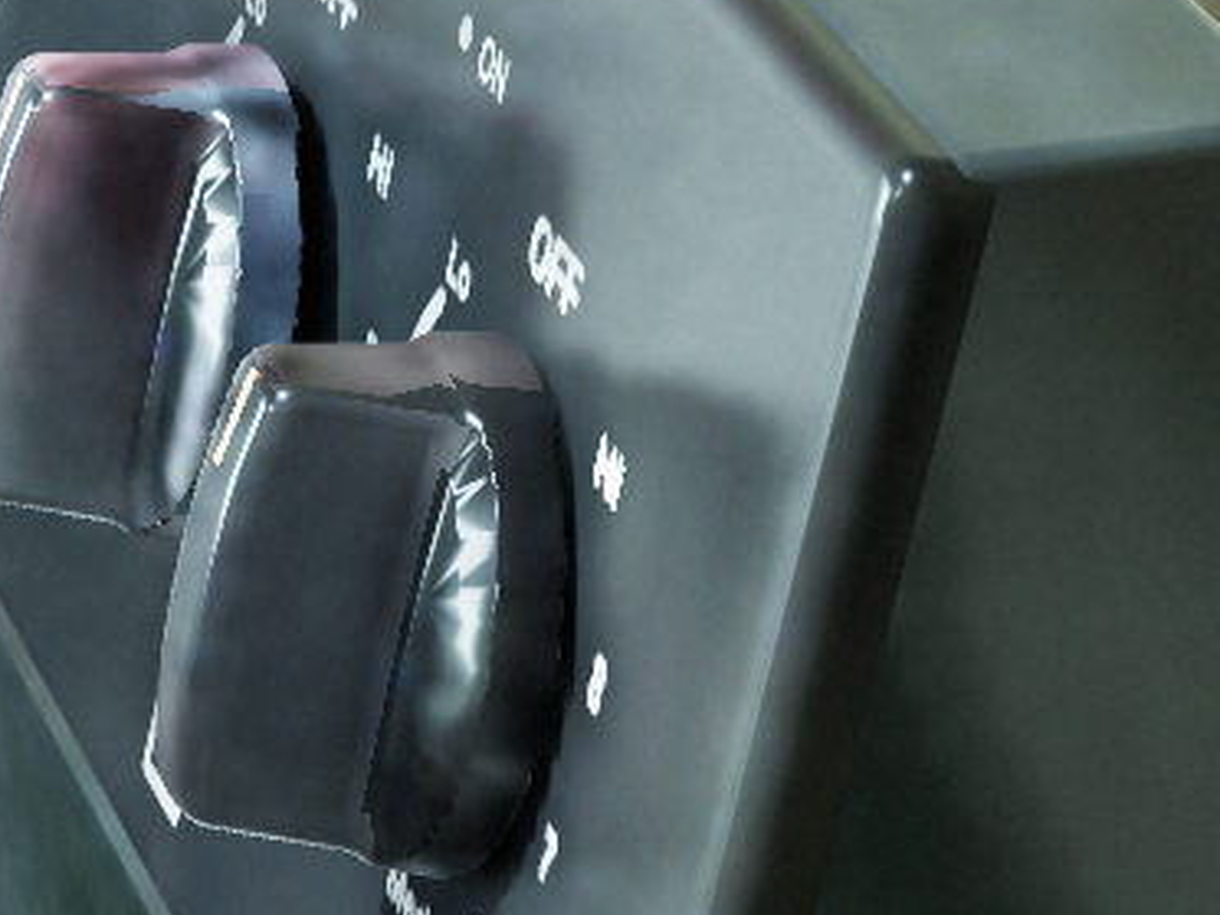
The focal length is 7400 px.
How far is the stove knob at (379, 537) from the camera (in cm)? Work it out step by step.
True span ≈ 4.8 cm
Endpoints: (328, 848), (413, 338)
Span in the image = sqrt((413 - 328)^2 + (848 - 338)^2) = 517 px
Distance = focal length * true span / span in the image = 7400 * 4.8 / 517 = 68.7 cm
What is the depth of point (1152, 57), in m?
0.63
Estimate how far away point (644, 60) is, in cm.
66.8
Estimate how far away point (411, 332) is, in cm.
71.9
